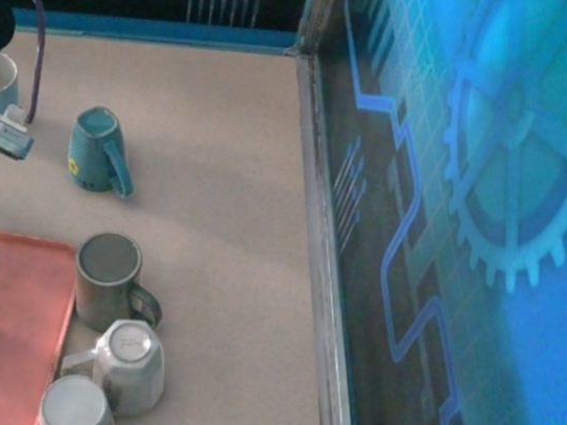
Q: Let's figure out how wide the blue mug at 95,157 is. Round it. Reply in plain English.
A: About 3 inches.
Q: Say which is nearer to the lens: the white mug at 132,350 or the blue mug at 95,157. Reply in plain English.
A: The white mug is closer to the camera.
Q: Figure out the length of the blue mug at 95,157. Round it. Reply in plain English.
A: I'd guess 5 inches.
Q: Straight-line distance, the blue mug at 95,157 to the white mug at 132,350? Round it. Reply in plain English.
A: I get 12 inches.
